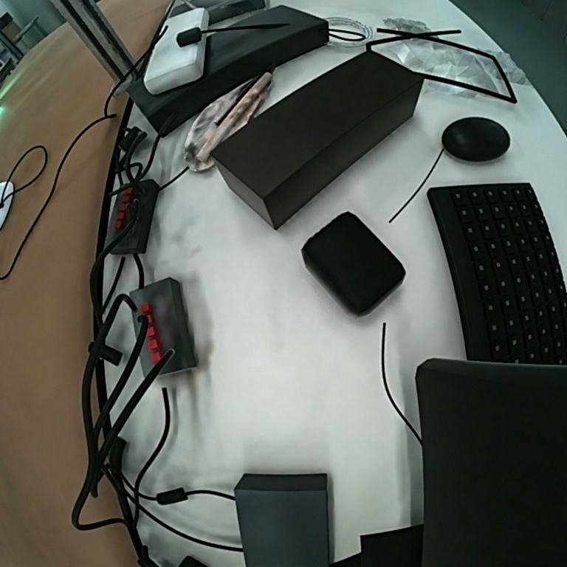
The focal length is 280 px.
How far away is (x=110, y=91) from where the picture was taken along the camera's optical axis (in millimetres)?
356

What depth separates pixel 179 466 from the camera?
236 millimetres

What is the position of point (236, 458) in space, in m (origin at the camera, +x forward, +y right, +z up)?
(0.233, -0.045, -0.166)

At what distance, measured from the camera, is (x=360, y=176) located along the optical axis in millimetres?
276

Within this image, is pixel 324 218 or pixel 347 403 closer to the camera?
pixel 347 403

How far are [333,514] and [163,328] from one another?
246 mm

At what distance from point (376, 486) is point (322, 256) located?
0.718 ft

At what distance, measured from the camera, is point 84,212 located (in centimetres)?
31.2

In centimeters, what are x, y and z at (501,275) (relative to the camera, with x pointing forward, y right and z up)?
(22.0, 21.3, 0.8)

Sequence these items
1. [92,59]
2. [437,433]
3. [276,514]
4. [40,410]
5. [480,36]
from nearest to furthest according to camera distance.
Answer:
[437,433]
[276,514]
[40,410]
[480,36]
[92,59]

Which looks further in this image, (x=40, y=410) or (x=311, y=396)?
(x=40, y=410)

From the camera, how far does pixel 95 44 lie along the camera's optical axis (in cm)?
26.6

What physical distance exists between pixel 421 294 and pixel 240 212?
197 mm

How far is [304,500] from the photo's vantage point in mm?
184

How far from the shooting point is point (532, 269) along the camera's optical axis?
0.706 ft

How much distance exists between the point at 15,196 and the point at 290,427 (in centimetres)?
63.3

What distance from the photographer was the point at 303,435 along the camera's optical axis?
23.1cm
